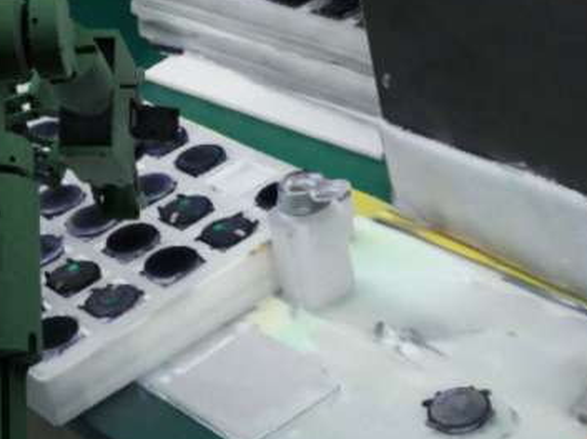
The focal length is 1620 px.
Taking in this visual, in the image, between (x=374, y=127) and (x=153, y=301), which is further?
(x=374, y=127)

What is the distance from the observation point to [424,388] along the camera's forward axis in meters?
1.313

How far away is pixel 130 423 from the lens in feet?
4.426

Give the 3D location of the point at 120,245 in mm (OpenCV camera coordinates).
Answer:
(-158, 24, 1484)

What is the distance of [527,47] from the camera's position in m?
1.283

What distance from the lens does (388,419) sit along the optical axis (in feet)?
4.225

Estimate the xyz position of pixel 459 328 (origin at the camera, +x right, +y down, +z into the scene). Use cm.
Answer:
(14.1, 9.2, 137.2)

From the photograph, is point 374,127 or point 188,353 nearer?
point 188,353

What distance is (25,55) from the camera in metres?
1.013

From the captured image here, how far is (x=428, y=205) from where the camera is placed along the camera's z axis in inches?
59.25

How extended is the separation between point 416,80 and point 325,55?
294 mm

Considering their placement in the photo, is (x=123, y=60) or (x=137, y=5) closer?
(x=123, y=60)

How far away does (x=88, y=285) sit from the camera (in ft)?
4.742

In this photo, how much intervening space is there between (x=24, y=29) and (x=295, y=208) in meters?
0.425

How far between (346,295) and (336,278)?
0.023m

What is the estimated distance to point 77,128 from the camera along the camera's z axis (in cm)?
114.8

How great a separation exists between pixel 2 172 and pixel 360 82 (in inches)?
29.24

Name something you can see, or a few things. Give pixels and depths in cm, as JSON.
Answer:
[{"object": "white tray", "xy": [187, 301], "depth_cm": 140.5}, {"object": "square sheet", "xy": [236, 374], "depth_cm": 136.8}]
